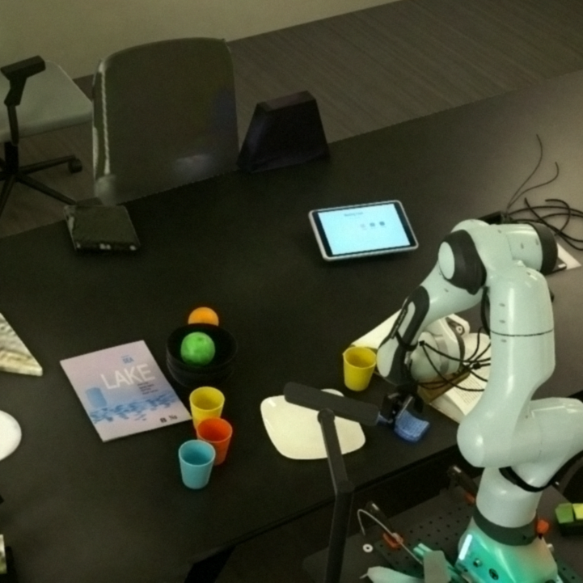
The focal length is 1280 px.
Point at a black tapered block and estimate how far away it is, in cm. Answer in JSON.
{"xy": [265, 142], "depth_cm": 372.9}
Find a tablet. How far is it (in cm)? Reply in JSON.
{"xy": [381, 227], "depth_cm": 346.6}
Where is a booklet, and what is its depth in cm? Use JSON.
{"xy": [114, 400], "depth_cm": 295.1}
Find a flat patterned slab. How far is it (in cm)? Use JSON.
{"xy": [3, 347], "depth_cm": 308.3}
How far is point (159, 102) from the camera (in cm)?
381.9
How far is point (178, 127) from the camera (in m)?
3.875
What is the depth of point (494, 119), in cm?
406.7
